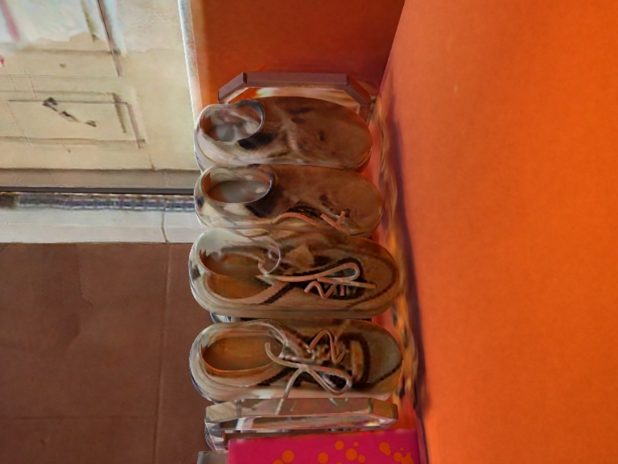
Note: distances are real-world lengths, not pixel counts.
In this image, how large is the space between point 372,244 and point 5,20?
0.61 metres

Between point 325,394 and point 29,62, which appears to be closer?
point 325,394

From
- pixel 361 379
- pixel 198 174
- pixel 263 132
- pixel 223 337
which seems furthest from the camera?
pixel 198 174

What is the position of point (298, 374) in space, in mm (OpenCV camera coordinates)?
(-12, 161, 725)

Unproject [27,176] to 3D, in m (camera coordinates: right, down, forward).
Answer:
(-0.579, -0.114, 1.317)

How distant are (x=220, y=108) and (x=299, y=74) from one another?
0.403 feet

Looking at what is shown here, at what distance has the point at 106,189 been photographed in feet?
4.49

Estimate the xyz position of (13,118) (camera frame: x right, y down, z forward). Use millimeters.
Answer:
(-526, -201, 1138)

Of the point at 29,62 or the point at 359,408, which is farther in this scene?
the point at 29,62

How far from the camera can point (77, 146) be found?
3.981 ft

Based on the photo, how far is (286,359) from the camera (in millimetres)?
741

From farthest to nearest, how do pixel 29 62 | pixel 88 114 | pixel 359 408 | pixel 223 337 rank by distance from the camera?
pixel 88 114
pixel 29 62
pixel 223 337
pixel 359 408

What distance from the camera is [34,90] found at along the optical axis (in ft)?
3.51

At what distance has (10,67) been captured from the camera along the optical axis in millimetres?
1009

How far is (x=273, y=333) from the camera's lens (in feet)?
2.57

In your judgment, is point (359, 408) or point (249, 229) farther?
point (249, 229)

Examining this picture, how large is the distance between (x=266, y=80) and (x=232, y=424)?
1.513 ft

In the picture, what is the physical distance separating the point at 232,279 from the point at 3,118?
0.62m

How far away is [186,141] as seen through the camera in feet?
4.00

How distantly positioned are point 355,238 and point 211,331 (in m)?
0.23

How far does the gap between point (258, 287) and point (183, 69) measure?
1.421ft

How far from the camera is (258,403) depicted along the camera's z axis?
0.70 m

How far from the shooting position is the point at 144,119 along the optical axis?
45.36 inches
